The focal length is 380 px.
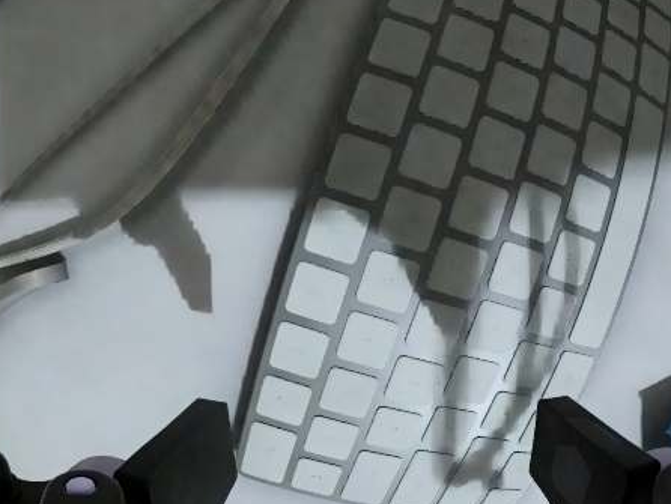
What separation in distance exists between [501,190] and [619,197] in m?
0.046

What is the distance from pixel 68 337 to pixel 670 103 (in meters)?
0.262

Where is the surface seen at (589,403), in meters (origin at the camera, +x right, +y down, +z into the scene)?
(0.096, 0.062, 0.118)

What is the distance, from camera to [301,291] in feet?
0.361

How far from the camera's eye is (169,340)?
127 millimetres

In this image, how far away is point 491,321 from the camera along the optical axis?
0.359 feet

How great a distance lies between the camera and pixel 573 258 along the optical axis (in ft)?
0.347

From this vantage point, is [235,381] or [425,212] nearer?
[425,212]

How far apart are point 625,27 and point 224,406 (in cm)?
17.3

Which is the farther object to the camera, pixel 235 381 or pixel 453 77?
pixel 235 381

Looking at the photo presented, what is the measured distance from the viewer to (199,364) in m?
0.127

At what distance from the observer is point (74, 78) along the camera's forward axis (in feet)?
0.387

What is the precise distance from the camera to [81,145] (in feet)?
0.397

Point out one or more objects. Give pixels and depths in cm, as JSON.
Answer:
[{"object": "white keyboard", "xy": [422, 375], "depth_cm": 11.3}]

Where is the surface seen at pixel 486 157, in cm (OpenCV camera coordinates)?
(4.4, -2.7, 10.2)

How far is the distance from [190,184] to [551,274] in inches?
4.72

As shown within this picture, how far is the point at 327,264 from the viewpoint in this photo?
4.31 inches
